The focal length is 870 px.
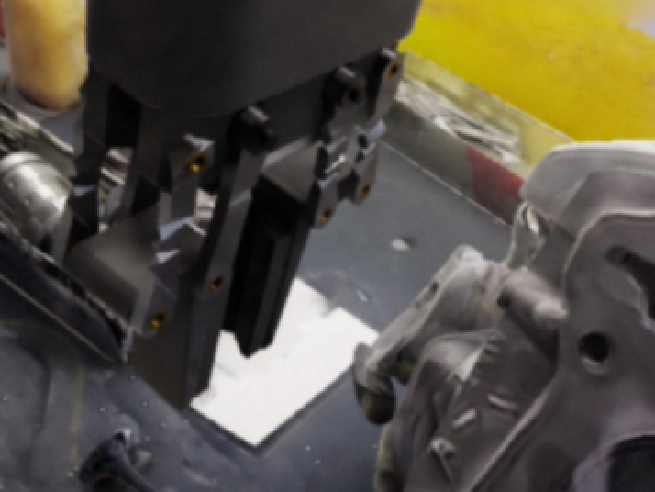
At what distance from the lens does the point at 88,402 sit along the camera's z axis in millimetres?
392

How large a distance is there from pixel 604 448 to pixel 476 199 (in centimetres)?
31.3

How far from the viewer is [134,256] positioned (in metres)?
0.226

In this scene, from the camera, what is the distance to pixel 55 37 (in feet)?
1.725

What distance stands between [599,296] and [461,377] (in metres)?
0.055

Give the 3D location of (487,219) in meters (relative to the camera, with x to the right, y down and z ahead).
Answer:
(0.099, -0.017, 0.532)

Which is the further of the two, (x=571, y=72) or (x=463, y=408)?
(x=571, y=72)

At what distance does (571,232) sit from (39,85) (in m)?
0.397

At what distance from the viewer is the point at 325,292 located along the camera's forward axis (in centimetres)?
46.3

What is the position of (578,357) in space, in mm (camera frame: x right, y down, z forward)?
(72, 32, 246)

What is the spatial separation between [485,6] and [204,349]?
40.4 cm

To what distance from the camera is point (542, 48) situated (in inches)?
22.46

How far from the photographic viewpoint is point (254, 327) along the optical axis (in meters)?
0.285

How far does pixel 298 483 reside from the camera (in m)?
0.372

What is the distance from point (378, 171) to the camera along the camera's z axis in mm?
555
